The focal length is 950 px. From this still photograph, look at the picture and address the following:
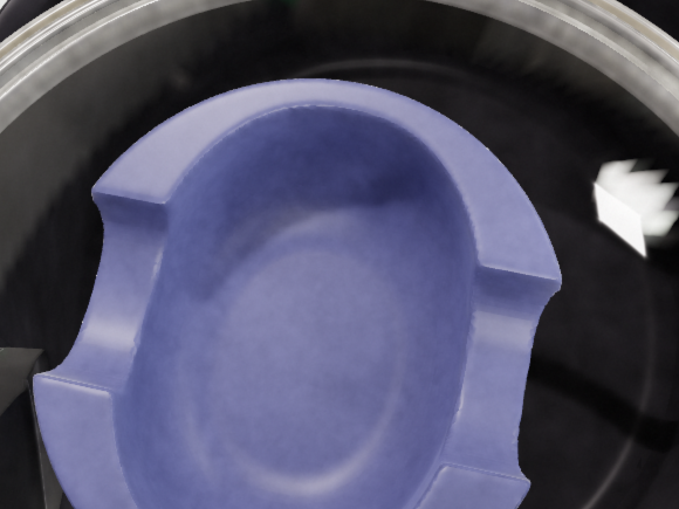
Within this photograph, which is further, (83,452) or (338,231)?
(338,231)

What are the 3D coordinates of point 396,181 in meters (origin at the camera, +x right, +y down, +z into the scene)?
(0.007, -0.009, 0.115)

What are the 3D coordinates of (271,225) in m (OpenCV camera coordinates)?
(-0.009, -0.004, 0.120)

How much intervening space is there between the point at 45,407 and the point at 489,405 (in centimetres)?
4.8

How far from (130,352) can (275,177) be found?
1.10 inches

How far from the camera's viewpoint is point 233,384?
0.115 metres

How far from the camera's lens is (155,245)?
11.0 centimetres

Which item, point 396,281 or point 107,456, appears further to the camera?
point 396,281

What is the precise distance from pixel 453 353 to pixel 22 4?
120 mm

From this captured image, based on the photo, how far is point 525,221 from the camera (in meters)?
0.104

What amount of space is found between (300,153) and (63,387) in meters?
0.039

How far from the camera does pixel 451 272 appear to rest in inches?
4.44

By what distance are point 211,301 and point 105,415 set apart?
23 mm

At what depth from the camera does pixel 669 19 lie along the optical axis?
0.197m

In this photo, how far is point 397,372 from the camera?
115mm

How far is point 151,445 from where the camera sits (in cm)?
10.7

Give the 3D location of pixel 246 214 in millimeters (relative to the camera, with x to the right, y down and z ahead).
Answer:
(-12, -5, 119)

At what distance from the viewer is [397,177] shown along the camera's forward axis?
0.115m

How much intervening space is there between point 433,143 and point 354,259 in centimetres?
2.0

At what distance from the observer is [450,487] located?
0.314 ft
